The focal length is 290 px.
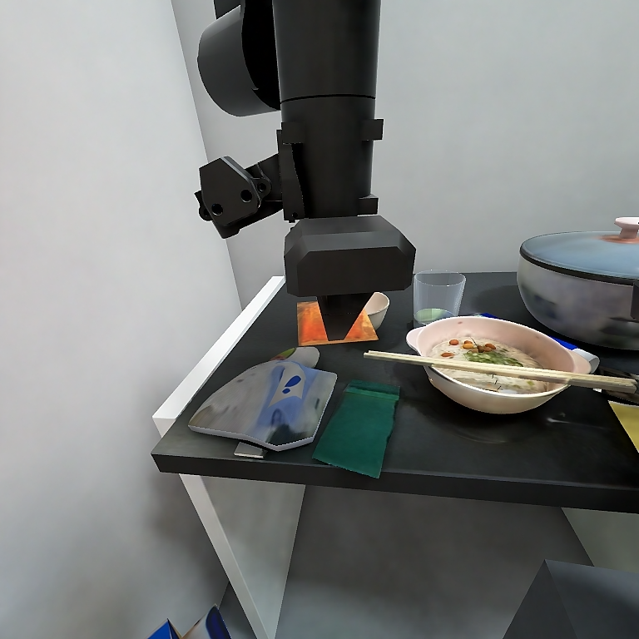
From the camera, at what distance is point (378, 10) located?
0.149m

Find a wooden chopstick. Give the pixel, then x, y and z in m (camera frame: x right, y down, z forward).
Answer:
[531,374], at (0.204, 0.053, 0.282)

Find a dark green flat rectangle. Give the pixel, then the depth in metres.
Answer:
[364,448], 0.292 metres

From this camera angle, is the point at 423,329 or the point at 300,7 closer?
the point at 300,7

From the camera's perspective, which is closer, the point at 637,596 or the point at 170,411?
the point at 637,596

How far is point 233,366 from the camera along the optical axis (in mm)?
444

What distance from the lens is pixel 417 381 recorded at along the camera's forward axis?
0.380m

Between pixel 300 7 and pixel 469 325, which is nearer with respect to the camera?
pixel 300 7

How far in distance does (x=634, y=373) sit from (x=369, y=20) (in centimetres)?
47.2

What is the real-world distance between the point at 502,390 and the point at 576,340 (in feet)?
0.748

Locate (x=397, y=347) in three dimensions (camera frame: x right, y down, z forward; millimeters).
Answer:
(120, 43, 453)

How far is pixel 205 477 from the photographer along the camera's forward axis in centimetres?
42.0

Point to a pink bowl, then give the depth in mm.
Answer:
(538, 345), 353 mm

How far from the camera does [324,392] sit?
0.329 meters

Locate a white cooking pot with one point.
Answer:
(586, 309)

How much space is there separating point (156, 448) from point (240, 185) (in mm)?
299

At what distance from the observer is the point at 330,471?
0.286 m

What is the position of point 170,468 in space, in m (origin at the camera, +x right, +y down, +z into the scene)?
(-0.165, 0.164, 0.323)

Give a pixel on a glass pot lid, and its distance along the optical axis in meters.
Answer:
[612,250], 0.378 meters

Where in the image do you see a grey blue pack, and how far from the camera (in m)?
(287, 413), 0.290 m

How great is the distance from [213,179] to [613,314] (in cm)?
46.8

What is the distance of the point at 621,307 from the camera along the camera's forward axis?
1.149 feet

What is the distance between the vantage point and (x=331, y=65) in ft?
0.479
